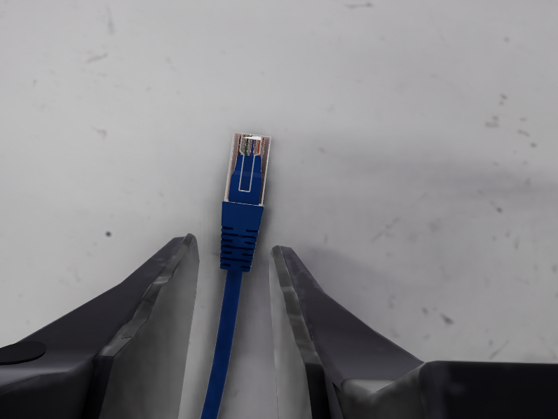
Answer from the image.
Range to the blue ethernet cable at (221, 337)?
1: 7.0 inches
2: 10.7 inches
1
Check whether the distance from the camera to the spot at (90, 201) is below 10 inches.
1: No
2: Yes
2
I'm checking: the spot at (94, 255) further than 3 inches from the camera?
1: Yes
2: No
1
In this photo, does the spot at (495, 52) lie less than 3 inches from the point the shot was taken from?
1: Yes
2: No
2
